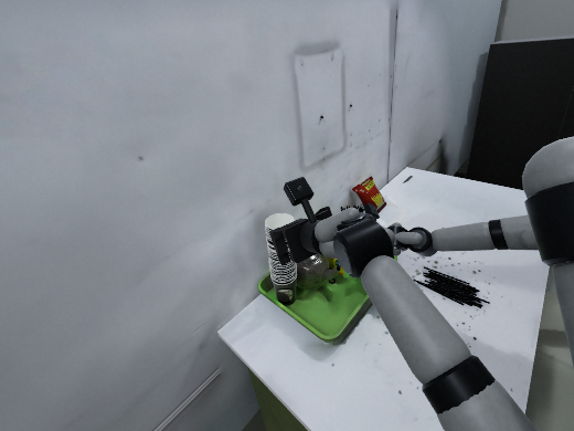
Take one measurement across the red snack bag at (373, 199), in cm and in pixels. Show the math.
True span ≈ 13.6 cm
Edges: (362, 183), (380, 210)
Span in pixels = sqrt((380 - 362)^2 + (210 - 183)^2) = 32 px
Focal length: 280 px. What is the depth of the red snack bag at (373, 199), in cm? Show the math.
Distance from the camera = focal length * true span / span in pixels = 280 * 13.6 / 32 = 119.0 cm
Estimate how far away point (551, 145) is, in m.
0.26
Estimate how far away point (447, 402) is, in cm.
24.6
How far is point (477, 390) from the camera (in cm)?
24.0
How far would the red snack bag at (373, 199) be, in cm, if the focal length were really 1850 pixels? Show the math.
Distance from the camera = focal length * true span / span in pixels = 1850 * 13.6 / 32 = 786.2 cm
